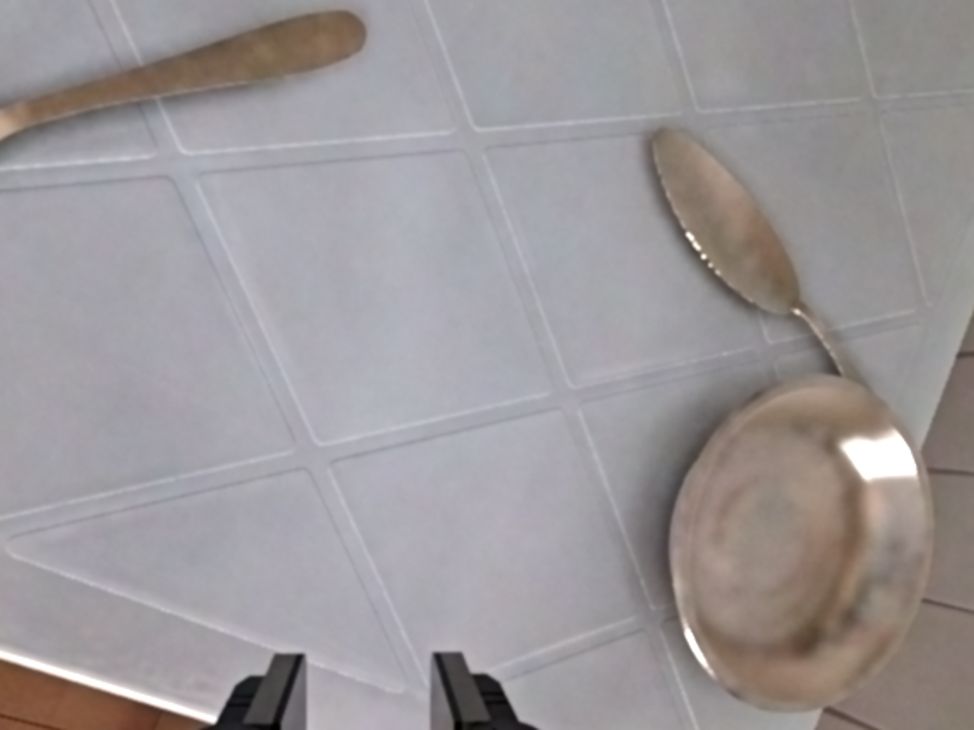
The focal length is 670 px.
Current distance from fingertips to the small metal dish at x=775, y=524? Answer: Around 26.3 cm
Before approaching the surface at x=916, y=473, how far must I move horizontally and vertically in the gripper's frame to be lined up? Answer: Right 25.9 cm and up 3.4 cm
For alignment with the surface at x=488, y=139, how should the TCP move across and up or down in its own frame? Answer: Right 4.8 cm and up 17.2 cm
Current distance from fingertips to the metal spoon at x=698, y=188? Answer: Around 27.2 cm
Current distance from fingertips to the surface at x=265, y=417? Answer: Around 12.8 cm
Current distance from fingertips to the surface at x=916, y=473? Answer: Around 30.9 cm
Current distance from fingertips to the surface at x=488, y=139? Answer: Around 22.3 cm
